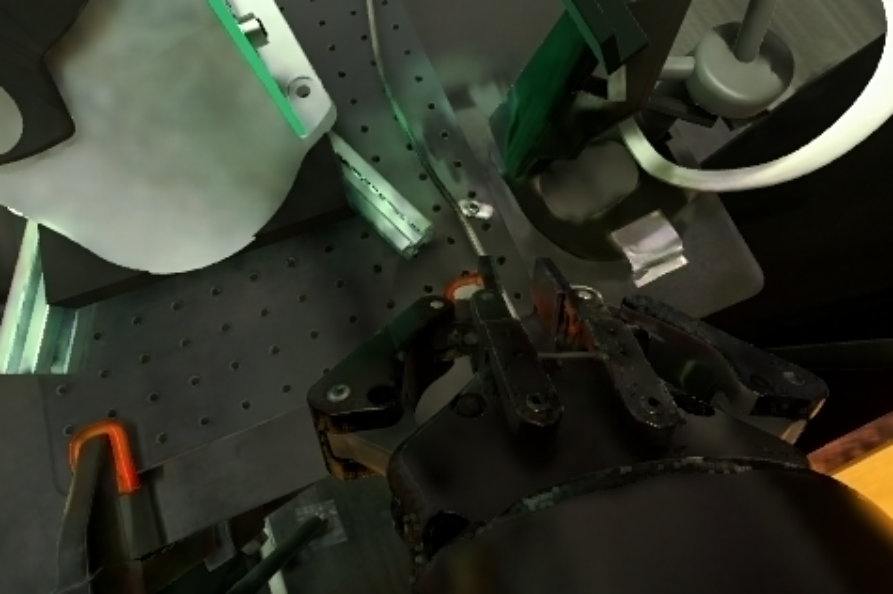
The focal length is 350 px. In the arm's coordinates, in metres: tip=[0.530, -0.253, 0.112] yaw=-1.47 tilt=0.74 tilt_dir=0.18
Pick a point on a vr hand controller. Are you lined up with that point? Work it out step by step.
Vr hand controller: at (730, 61)
Going straight down, the gripper lands at: (504, 290)
Gap right in the image ≈ 0.101 m
Gap up in the image ≈ 0.090 m
Image right, in the arm's axes = (cos(yaw), sin(yaw)) = (cos(-1.47), sin(-1.47)) = (0.101, -0.995)
Image up, in the arm's axes = (-sin(yaw), cos(yaw)) = (0.995, 0.101)
Move = gap right × image right + gap up × image up = 0.101 × (0.101, -0.995) + 0.090 × (0.995, 0.101) = (0.100, -0.091) m
Goal = tip + move = (0.530, -0.253) + (0.100, -0.091) = (0.630, -0.344) m
Length of the move = √(0.100² + (-0.091)²) = 0.135 m
Lined up (within 0.02 m)? 0.135 ≥ 0.02, so no
